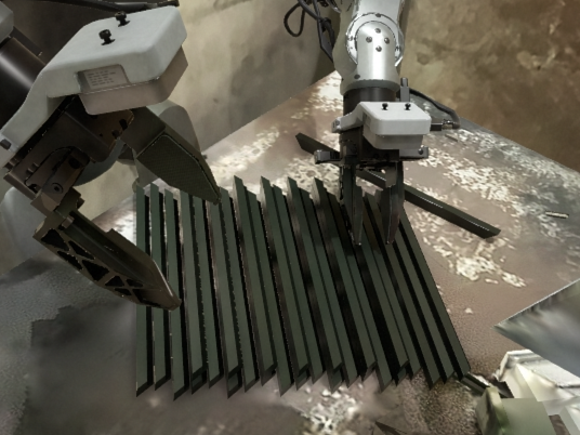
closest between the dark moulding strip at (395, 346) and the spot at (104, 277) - The spot at (104, 277)
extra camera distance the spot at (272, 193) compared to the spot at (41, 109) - 386 mm
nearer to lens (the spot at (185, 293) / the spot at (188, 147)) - The spot at (188, 147)
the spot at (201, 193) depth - 434 mm
